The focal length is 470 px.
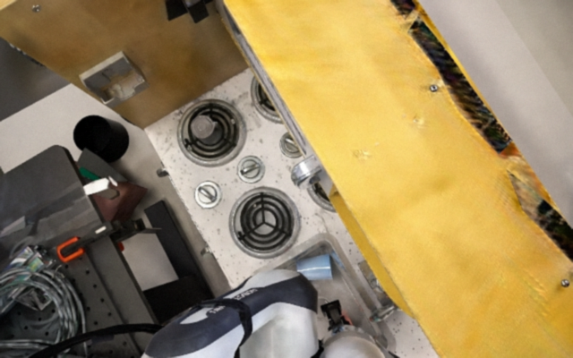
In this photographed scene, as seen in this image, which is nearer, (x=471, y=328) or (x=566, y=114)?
(x=471, y=328)

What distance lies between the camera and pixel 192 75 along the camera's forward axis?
83.1 centimetres

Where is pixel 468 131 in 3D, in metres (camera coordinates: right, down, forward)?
(0.181, -0.048, 0.468)

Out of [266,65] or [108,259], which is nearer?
[266,65]

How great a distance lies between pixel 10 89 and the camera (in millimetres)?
1553

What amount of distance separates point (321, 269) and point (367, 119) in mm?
476

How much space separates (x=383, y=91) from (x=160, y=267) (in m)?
1.15

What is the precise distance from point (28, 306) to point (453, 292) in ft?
2.04

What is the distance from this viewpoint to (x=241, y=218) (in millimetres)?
873

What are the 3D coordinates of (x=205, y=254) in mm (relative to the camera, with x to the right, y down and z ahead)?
(-160, 149, 927)

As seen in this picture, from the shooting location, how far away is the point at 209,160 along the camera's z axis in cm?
90.1

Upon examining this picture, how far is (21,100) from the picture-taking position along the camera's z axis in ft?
5.07

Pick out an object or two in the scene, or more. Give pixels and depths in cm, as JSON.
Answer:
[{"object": "coiled grey cable", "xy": [61, 280], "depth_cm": 72.0}, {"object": "blue cup", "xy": [312, 267], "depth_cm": 89.5}, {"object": "hob knob", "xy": [248, 167], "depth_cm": 88.3}]

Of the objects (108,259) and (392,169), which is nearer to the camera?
(392,169)

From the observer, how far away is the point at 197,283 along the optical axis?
4.426 feet

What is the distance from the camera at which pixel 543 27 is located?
1477 mm

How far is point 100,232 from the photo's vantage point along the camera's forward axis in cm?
71.7

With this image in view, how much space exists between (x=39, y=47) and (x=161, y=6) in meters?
0.16
